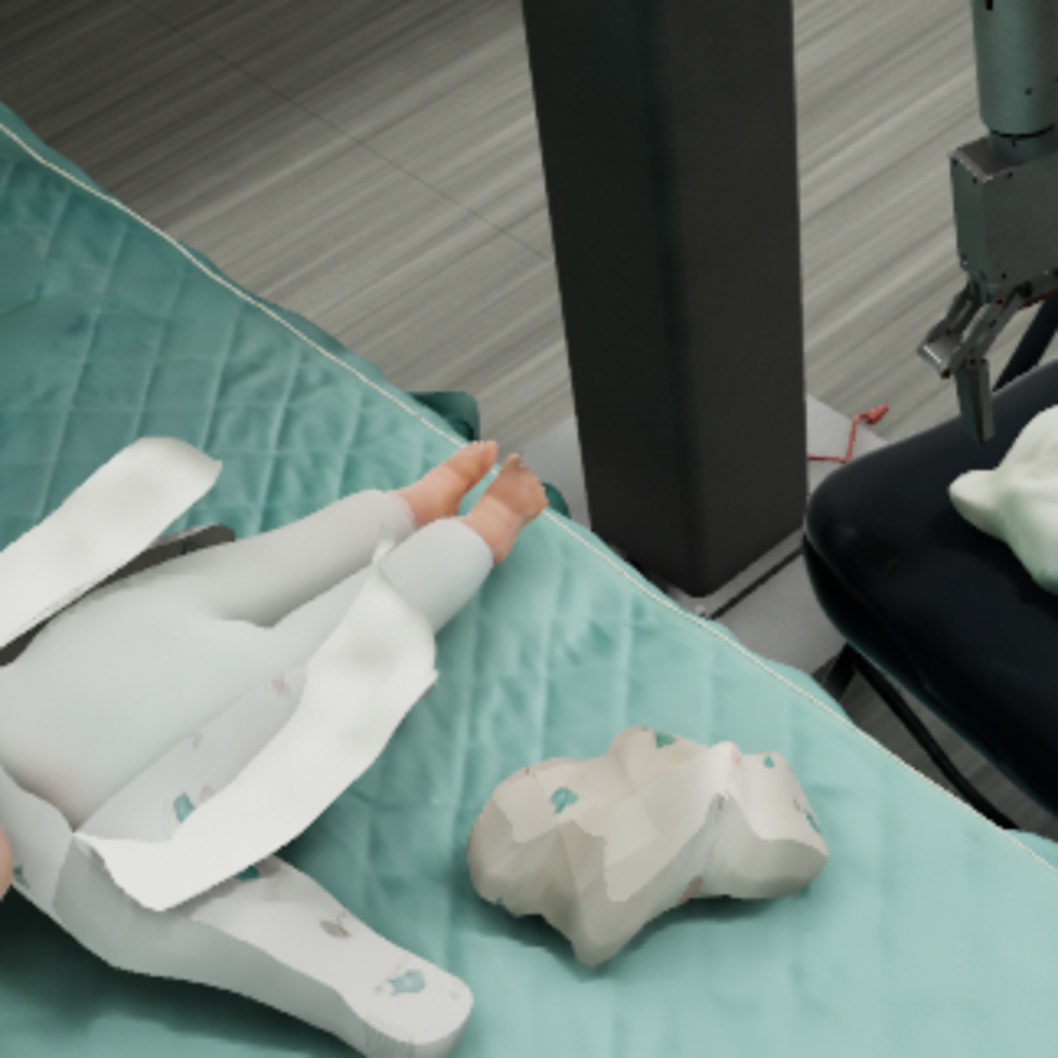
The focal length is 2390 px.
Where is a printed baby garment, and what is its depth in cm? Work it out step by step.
Pixel: (635, 850)
Edge pixels: (480, 893), (796, 781)
Size in pixels = √((796 − 480)² + (893 − 781)²) = 335 px
Real size ≈ 17.7 cm
Distance from the camera = focal length × real size ÷ size in pixels = 2390 × 17.7 ÷ 335 = 126.3 cm
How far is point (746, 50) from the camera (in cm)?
184.8
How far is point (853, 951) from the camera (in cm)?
125.3
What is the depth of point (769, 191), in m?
1.965
